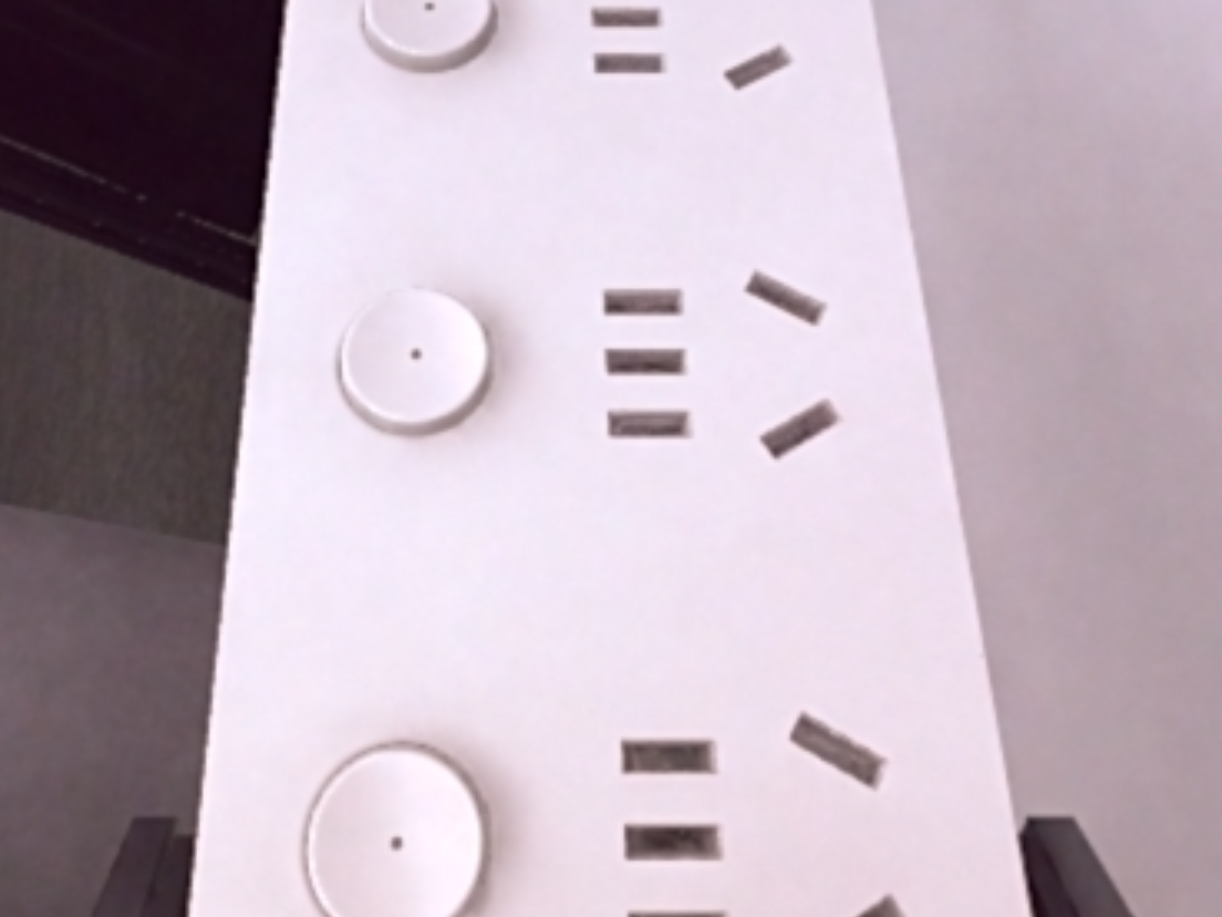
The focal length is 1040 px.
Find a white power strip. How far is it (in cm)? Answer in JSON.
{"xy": [662, 709], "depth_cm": 8.8}
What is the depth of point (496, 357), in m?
0.101
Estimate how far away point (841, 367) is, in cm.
10.1
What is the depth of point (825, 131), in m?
0.112
